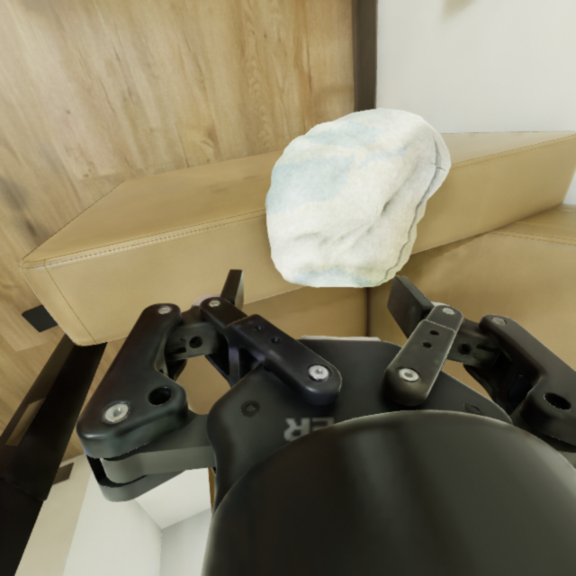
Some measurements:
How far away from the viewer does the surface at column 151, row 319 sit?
Approximately 4.0 inches
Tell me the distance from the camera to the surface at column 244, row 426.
Approximately 2.7 inches
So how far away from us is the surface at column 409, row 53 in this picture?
Approximately 26.7 inches
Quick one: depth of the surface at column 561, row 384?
Approximately 3.3 inches
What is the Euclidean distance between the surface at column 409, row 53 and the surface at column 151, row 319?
Approximately 34.8 inches
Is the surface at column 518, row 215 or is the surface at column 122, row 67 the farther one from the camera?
The surface at column 122, row 67
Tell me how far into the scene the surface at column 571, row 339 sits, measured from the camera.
Approximately 15.0 inches
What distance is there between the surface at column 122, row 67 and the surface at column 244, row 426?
Approximately 38.4 inches
